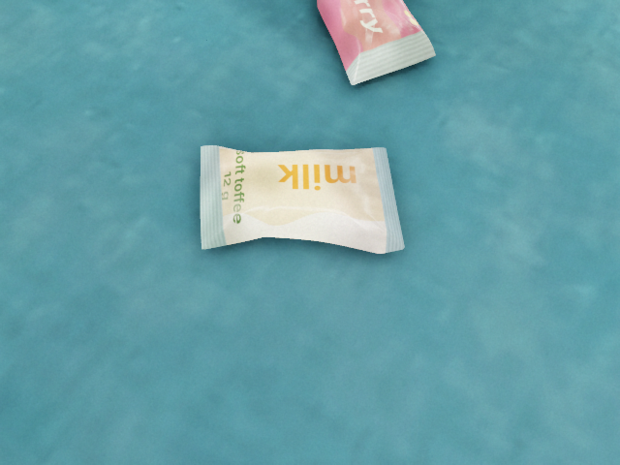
* **camera proximity the point at (295, 262) vs the point at (208, 108):** The point at (295, 262).
* **the pink wrapped candy at (359, 42) depth from viewpoint:** 6.4 inches.
* **the point at (140, 97) distance from viewpoint:** 6.3 inches.
